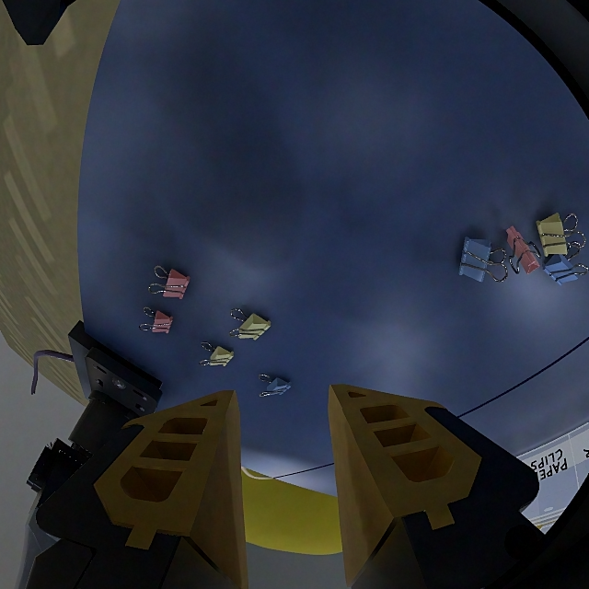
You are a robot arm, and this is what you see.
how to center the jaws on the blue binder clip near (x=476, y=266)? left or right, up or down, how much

right 69 millimeters and up 40 millimeters

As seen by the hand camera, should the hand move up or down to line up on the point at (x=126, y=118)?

up

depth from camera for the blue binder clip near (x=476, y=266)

91 millimeters

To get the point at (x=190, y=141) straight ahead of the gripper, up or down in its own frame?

up

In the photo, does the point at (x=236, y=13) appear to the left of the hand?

yes

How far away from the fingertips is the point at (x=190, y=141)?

93 millimeters

